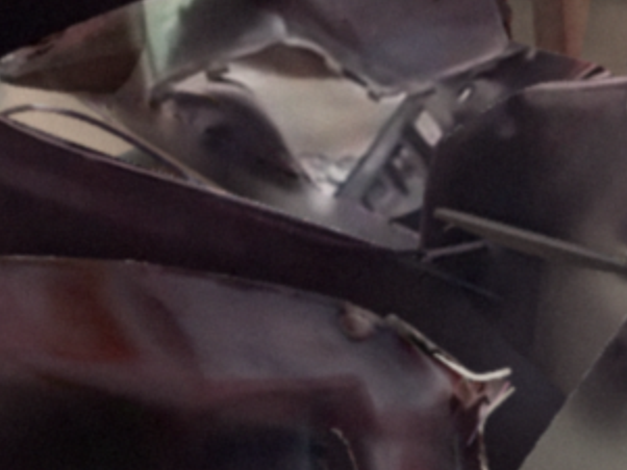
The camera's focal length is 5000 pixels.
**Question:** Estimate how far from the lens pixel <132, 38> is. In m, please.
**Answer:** 2.95

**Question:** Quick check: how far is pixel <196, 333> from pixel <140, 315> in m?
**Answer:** 0.04

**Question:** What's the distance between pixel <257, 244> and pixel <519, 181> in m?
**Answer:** 0.15

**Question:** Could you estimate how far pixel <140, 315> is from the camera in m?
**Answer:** 2.67

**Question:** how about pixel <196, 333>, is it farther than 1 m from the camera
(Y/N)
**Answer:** Y

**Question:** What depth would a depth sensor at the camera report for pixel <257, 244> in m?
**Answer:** 2.81

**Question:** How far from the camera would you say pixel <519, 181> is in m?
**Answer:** 2.78

